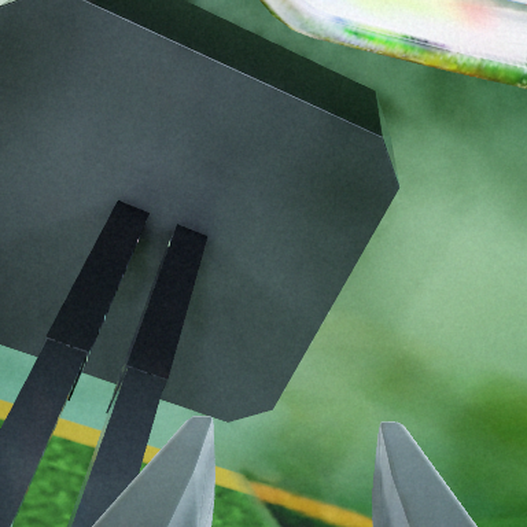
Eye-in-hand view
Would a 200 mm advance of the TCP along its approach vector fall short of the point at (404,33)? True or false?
false
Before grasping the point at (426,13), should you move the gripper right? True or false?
true
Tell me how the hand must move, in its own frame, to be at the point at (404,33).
Move 22 mm right, 33 mm up and 97 mm forward.
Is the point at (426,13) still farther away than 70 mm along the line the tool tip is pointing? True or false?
true
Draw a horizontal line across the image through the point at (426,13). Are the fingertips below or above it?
In the image, the fingertips are below the point at (426,13).
